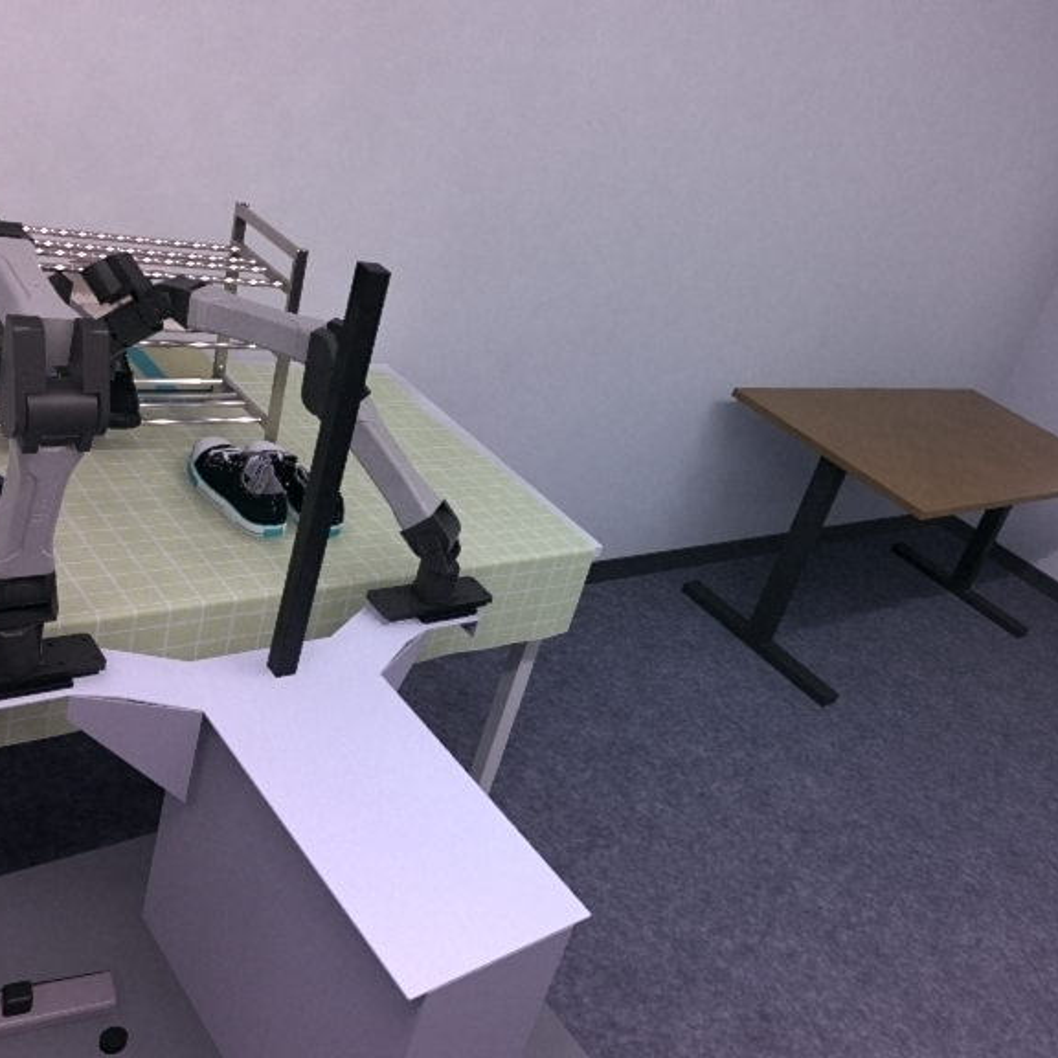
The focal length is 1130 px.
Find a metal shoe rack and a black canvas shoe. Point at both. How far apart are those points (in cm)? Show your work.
Metal shoe rack: at (76, 250), depth ≈ 174.0 cm
Black canvas shoe: at (208, 469), depth ≈ 185.1 cm
Difference across the image ≈ 36.6 cm
Depth difference = 185.1 − 174.0 = 11.1 cm
Straight-line distance = √(difference across the image² + depth difference²) = √(36.6² + 11.1²) = 38.2 cm
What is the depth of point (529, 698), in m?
2.96
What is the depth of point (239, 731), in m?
1.40
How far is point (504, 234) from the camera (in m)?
2.66
